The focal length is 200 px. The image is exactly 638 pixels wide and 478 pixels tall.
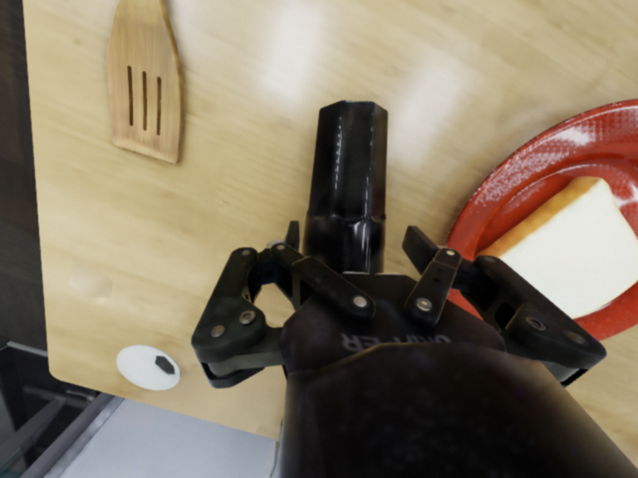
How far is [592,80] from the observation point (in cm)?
16.3

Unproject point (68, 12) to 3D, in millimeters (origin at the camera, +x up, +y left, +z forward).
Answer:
(178, 197, 155)

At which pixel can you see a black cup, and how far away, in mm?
[359,217], 140 mm

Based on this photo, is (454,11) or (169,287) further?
(169,287)

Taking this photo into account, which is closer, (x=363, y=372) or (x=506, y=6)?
(x=363, y=372)

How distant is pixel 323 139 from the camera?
14.2 centimetres

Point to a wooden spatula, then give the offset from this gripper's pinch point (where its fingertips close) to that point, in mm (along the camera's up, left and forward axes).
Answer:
[148,101], offset (107, 173, -1)

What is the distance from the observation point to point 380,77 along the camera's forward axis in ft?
0.541

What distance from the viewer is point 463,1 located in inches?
5.82

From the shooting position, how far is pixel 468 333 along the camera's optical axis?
0.072 meters

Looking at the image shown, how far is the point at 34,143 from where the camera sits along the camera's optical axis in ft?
0.618

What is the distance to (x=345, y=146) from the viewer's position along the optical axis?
0.133m

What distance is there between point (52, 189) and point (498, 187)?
0.432 m

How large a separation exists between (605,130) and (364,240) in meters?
0.214

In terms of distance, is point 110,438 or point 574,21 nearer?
point 574,21

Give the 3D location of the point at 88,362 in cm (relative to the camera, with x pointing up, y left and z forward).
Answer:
(-18.2, 33.9, 29.0)

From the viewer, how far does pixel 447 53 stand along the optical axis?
0.159 metres

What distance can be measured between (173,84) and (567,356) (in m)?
0.283

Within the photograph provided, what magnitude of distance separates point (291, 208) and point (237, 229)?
64 millimetres
